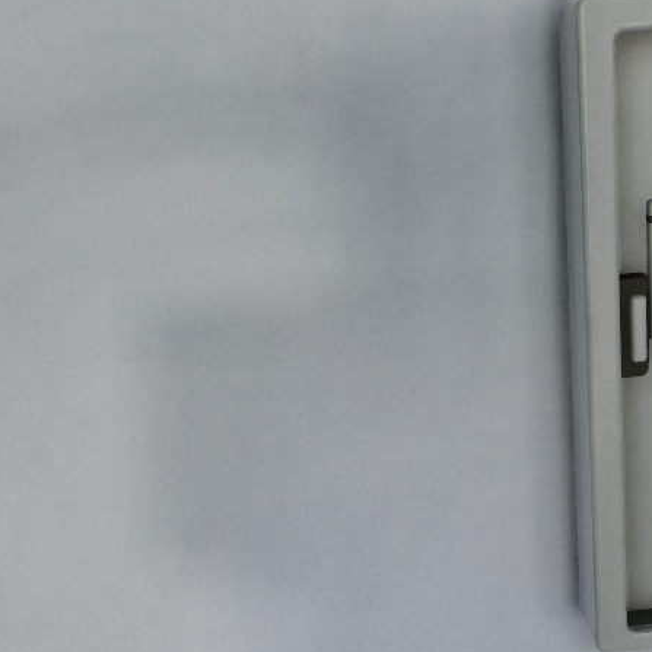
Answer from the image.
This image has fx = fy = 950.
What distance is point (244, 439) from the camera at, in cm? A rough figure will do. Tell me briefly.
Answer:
24cm from the camera.
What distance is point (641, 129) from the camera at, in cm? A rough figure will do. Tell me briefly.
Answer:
22cm from the camera.
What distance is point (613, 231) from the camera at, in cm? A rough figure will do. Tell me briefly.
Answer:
21cm from the camera.
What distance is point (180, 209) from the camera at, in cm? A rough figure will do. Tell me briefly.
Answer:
23cm from the camera.
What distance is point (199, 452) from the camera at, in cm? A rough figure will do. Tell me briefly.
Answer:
25cm from the camera.
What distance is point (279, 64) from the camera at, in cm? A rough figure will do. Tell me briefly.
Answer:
22cm from the camera.
